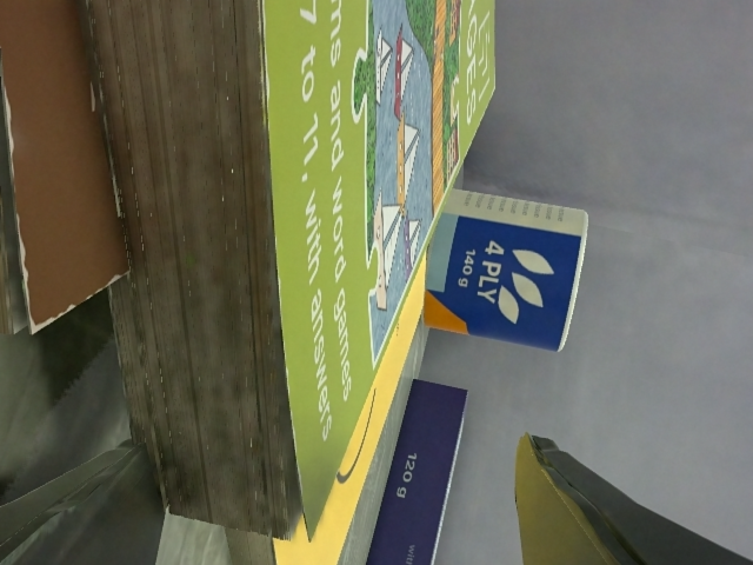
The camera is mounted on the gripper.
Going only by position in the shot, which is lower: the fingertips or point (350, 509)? point (350, 509)
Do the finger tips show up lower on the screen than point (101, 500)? no
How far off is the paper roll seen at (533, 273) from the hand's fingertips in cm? 43.6cm
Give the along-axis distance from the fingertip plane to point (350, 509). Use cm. 10.2cm
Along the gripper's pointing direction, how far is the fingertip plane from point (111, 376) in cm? 1.8cm
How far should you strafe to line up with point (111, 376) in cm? left: 4.3cm
